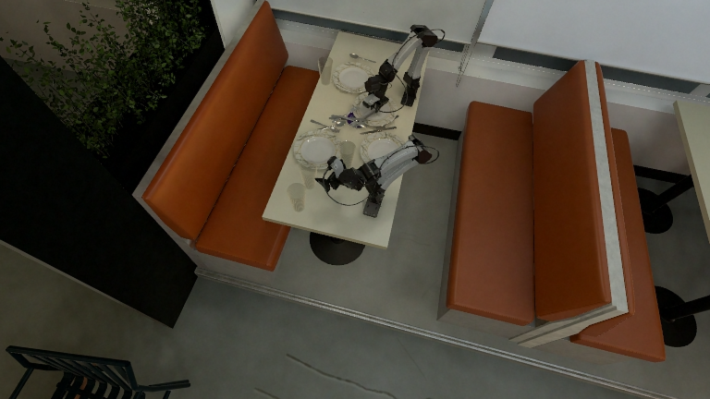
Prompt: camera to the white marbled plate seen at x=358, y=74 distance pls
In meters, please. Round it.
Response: 2.2

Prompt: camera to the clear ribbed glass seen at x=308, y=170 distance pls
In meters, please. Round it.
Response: 1.8

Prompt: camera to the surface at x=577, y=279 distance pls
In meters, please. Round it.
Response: 1.6

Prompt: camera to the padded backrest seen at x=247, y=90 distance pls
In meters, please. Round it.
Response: 2.1

